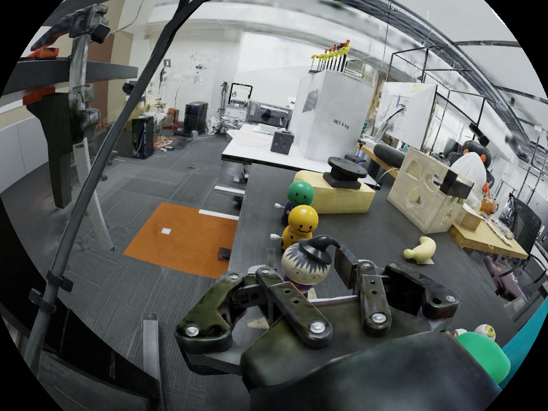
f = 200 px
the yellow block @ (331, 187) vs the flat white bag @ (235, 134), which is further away The flat white bag
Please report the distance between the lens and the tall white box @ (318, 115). 78.7 cm
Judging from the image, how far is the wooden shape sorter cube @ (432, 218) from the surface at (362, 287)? 35.9 cm
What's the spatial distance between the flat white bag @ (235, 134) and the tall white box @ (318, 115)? 46.1 cm
